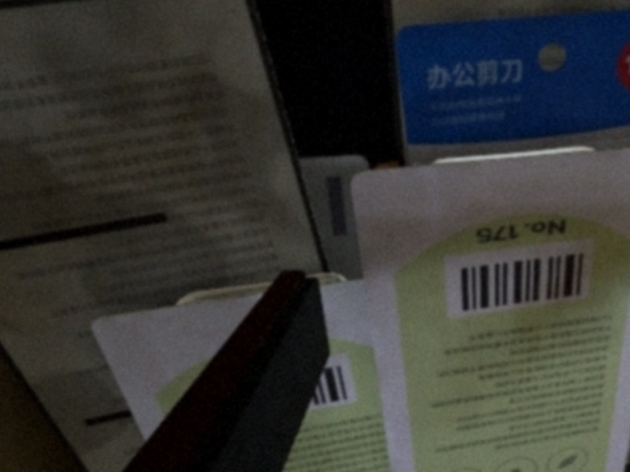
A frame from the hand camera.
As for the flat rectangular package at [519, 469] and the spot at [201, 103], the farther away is the flat rectangular package at [519, 469].
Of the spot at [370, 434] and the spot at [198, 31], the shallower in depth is the spot at [198, 31].
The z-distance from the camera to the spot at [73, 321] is 18.3 centimeters.
